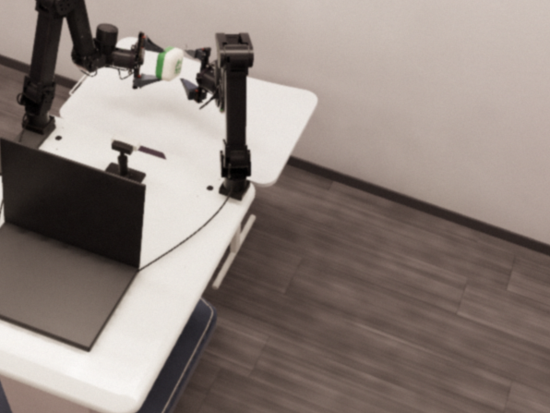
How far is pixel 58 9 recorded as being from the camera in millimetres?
2119

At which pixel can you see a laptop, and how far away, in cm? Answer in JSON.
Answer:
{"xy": [85, 233], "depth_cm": 199.1}

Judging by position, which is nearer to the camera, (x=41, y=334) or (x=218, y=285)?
(x=41, y=334)

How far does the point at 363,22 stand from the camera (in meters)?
2.77

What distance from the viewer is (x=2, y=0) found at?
340.4 cm

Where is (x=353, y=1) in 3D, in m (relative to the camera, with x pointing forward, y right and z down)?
(2.734, 0.268, -0.689)

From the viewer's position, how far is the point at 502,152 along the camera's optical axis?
2.91 metres

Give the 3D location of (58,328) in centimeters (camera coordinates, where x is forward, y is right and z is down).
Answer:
(186.0, -50.4, 28.5)

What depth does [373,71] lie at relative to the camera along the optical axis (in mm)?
2895

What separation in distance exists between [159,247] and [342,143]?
4.268ft

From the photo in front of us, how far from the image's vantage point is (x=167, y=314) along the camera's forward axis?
1.93 m

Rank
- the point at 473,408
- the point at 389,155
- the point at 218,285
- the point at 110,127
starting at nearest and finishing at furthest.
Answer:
the point at 110,127 → the point at 473,408 → the point at 218,285 → the point at 389,155

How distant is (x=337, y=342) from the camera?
279.5 cm

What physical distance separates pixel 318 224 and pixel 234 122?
3.754 feet

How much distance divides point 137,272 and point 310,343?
972 millimetres

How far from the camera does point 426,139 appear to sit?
300.6cm

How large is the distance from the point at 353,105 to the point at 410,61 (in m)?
0.32

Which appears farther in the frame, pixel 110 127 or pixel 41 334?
pixel 110 127
